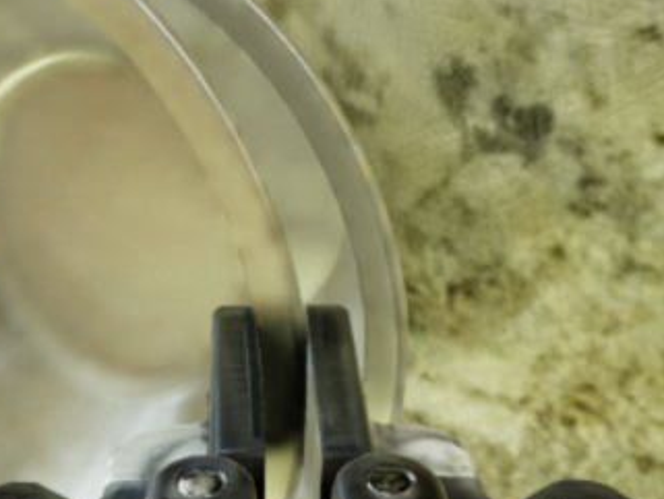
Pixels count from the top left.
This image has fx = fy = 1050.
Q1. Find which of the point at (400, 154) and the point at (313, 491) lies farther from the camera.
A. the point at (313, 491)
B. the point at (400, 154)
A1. B.

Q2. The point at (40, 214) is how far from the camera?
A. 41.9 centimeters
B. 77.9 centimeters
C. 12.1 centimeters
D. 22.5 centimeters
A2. D.

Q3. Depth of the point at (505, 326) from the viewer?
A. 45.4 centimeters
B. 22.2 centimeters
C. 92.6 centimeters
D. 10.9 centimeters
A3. B.

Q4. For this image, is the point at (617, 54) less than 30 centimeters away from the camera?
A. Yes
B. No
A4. A.

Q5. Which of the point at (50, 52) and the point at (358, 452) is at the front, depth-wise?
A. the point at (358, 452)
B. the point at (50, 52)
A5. A.

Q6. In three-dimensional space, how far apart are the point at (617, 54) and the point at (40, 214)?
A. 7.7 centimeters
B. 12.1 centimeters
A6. B.

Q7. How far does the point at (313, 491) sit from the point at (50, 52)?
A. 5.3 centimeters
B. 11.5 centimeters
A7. B.

